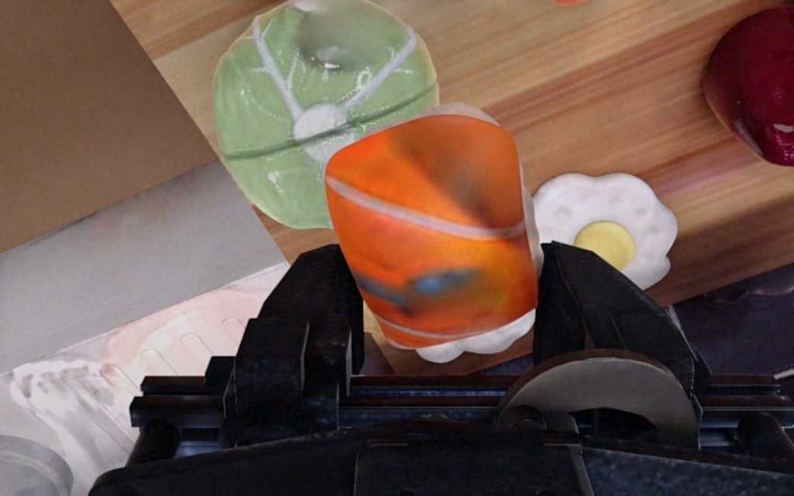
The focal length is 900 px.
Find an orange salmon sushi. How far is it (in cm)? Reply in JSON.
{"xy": [479, 256], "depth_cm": 14.6}
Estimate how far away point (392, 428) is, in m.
0.115
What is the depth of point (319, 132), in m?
0.218
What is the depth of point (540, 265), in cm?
16.7
